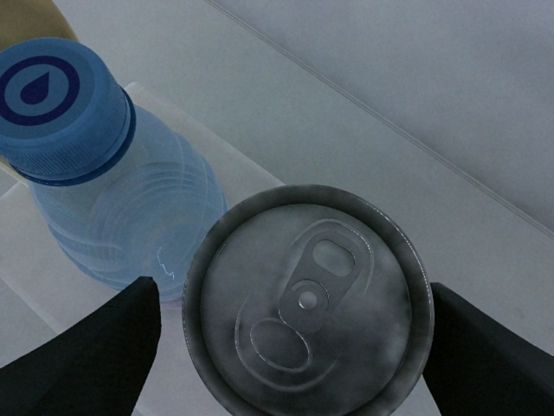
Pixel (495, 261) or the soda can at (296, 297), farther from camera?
pixel (495, 261)
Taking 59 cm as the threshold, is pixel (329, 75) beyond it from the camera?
no
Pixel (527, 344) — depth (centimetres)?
8.1 cm
